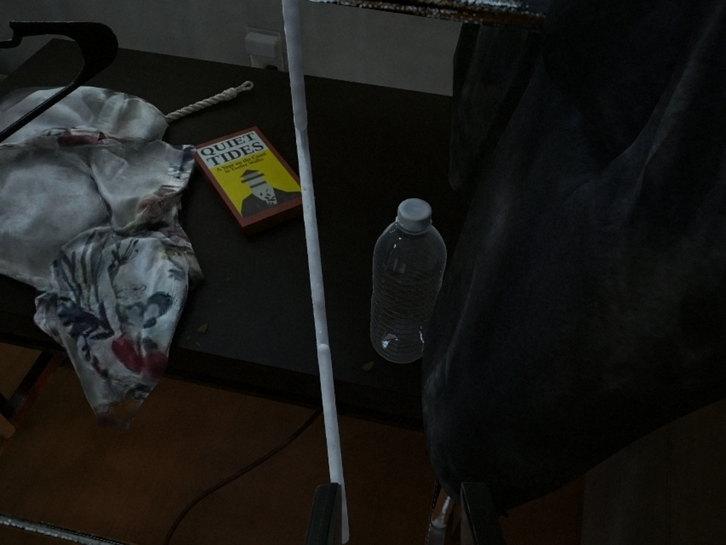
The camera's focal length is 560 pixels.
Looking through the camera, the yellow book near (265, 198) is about 74.1 cm away.
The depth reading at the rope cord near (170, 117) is 87.1 cm.
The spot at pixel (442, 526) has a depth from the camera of 80.9 cm.
